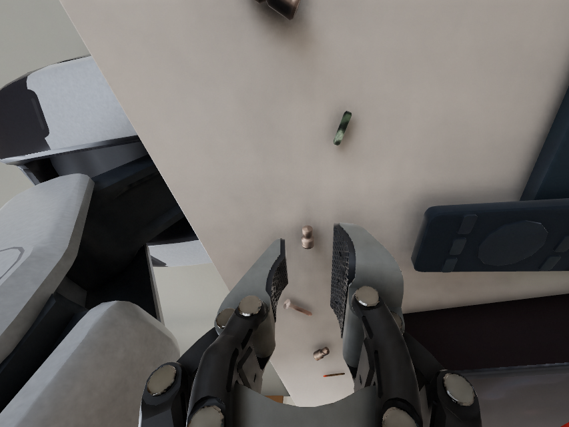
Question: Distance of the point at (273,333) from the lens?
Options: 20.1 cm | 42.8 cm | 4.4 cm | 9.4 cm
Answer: 9.4 cm

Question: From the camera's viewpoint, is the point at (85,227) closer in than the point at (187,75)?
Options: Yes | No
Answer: No

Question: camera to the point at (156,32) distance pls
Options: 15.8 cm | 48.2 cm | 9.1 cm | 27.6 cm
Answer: 9.1 cm

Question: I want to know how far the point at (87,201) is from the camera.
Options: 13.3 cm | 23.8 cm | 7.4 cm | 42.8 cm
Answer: 42.8 cm

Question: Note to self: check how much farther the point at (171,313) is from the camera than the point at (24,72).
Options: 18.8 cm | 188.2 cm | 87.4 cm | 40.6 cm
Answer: 87.4 cm

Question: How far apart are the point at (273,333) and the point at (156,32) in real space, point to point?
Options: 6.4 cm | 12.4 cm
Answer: 12.4 cm

